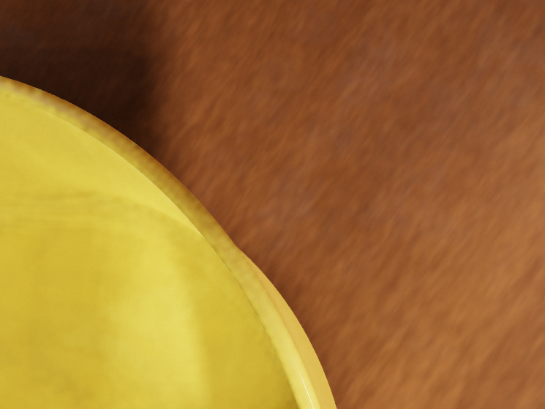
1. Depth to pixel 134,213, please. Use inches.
5
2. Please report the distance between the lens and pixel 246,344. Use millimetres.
128
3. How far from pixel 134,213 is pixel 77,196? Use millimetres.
10
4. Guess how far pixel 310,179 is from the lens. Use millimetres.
142
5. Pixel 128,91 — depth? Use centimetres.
15
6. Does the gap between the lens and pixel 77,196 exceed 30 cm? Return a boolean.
False
